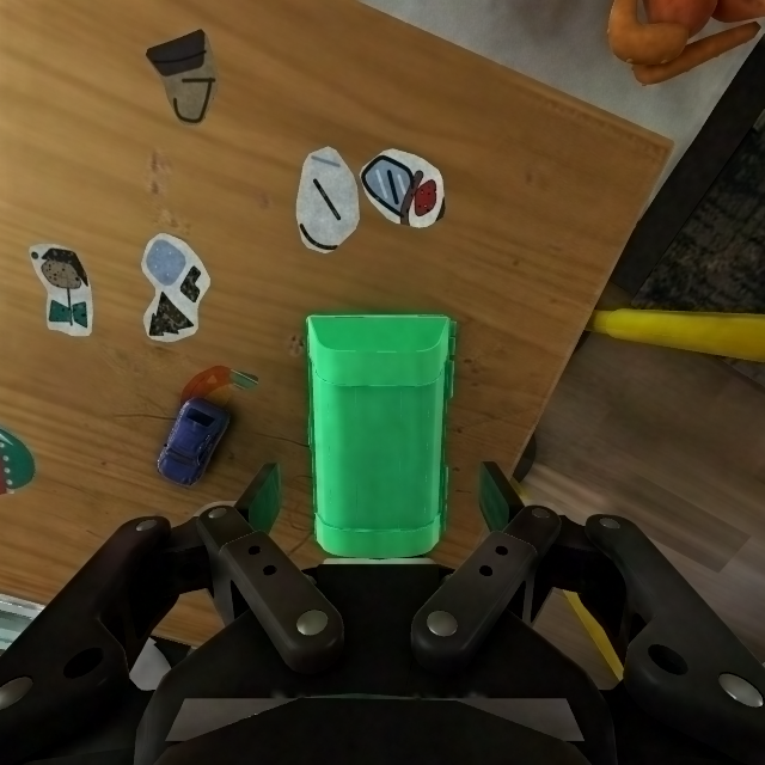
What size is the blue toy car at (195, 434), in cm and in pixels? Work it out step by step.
True size ≈ 6.8 cm
Opposite edges: (172, 481), (211, 402)
Size in pixels = √((211 − 172)² + (481 − 402)²) = 88 px
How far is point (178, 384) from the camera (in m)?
0.278
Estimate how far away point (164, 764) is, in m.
0.041
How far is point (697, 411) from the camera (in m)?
1.259
